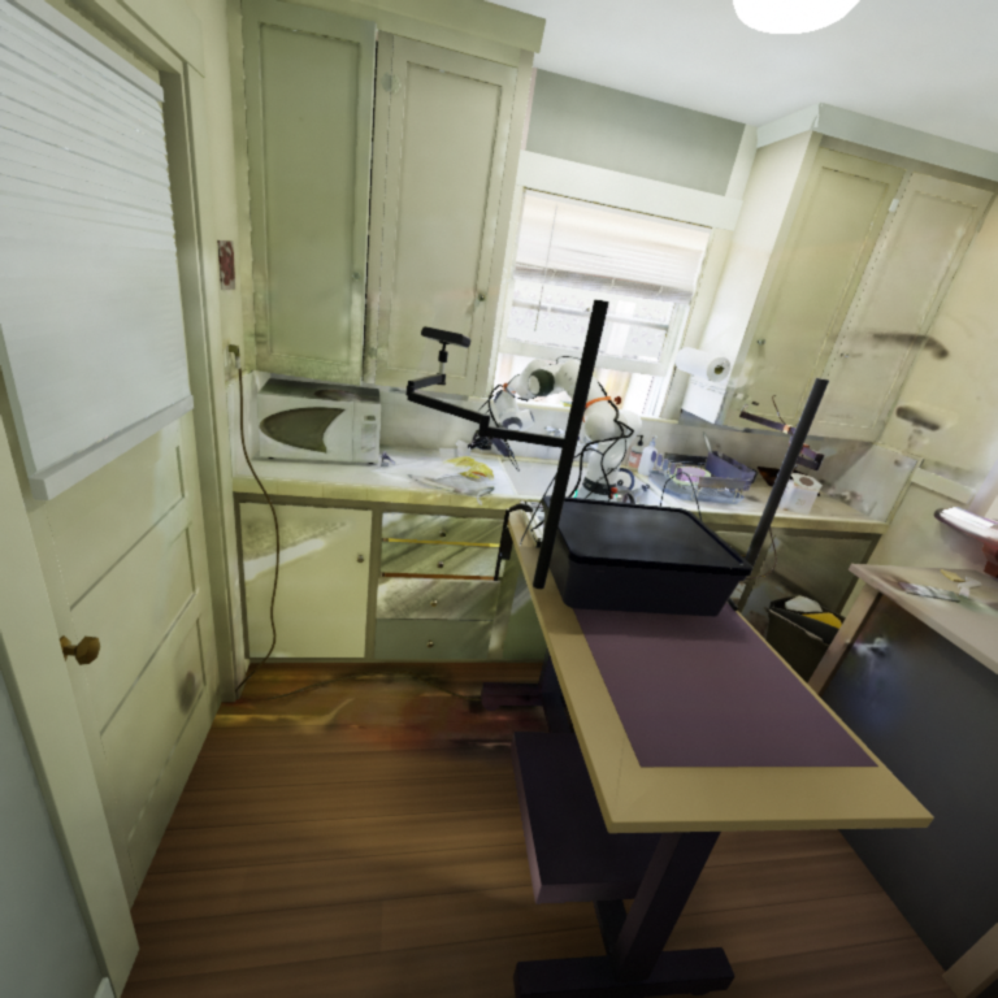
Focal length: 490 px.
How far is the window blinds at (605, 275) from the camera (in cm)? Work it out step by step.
Actual size: about 84.9 cm
Edges: (517, 257), (692, 294)
Size in the image = sqrt((692 - 517)^2 + (294 - 257)^2) = 179 px
Distance = focal length * actual size / size in the image = 490 * 84.9 / 179 = 232.4 cm
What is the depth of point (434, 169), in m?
1.66
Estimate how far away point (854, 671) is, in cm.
186.8
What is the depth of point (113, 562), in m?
1.14
